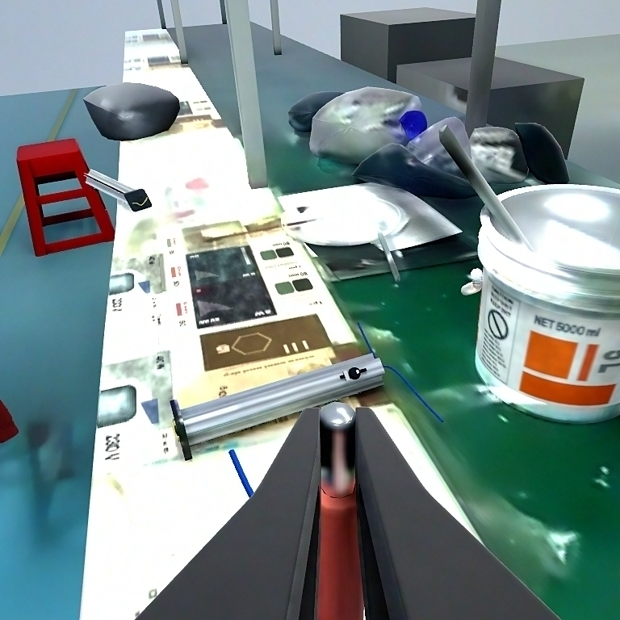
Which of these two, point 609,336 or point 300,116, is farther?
point 300,116

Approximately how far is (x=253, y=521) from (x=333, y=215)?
1.044 m

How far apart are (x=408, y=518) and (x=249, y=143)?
120.2 cm

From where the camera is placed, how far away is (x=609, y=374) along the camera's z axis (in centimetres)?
54.6

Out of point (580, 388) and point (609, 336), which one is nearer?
point (609, 336)

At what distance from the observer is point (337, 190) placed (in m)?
1.213

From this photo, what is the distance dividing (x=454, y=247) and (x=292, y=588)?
37.12 inches

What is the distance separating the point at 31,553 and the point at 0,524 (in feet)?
0.481

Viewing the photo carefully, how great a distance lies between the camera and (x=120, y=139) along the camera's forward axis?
164.5 centimetres

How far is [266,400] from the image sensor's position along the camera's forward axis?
1.951ft

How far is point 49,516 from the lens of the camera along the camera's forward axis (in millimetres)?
1399

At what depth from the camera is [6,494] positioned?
4.804ft

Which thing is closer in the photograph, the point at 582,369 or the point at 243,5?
the point at 582,369

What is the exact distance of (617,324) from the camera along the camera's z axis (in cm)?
50.8

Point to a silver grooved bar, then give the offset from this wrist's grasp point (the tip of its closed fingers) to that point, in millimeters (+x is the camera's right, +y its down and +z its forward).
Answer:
(275,399), offset (-44, 74, 486)

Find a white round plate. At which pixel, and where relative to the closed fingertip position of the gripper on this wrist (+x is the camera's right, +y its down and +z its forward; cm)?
[316,219], offset (0.6, -20.8, 96.6)

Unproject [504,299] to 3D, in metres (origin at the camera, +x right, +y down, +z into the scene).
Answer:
(0.205, -0.011, 0.562)

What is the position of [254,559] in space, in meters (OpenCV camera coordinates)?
(-0.006, 0.028, 0.061)

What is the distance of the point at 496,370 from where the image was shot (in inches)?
24.19
